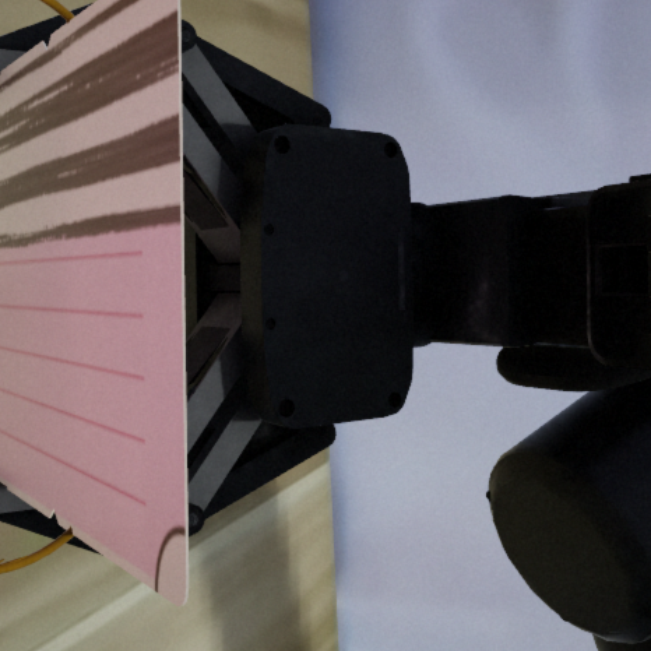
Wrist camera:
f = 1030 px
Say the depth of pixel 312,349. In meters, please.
0.271 meters
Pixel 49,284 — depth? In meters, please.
0.210 meters
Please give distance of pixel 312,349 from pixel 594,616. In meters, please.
0.162 meters
